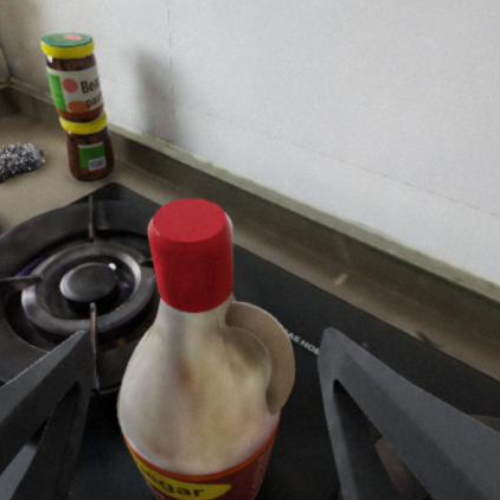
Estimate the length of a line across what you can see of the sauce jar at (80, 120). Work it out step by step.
Actual size ≈ 17.3 cm
Endpoints: (68, 47), (91, 181)
Size in pixels = √((91 − 68)² + (181 − 47)²) = 136 px
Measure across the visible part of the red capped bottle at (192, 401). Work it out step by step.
Actual size ≈ 8.4 cm
Endpoints: (123, 379), (277, 429)
Size in pixels = √((277 − 123)² + (429 − 379)²) = 162 px
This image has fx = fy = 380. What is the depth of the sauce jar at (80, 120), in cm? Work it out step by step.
Depth = focal length × actual size / size in pixels = 380 × 17.3 / 136 = 48.3 cm
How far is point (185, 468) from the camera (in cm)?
18.1
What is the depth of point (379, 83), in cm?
34.4
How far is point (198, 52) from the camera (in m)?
0.447
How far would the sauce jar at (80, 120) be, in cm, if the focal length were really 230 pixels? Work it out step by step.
Depth = focal length × actual size / size in pixels = 230 × 17.3 / 136 = 29.3 cm
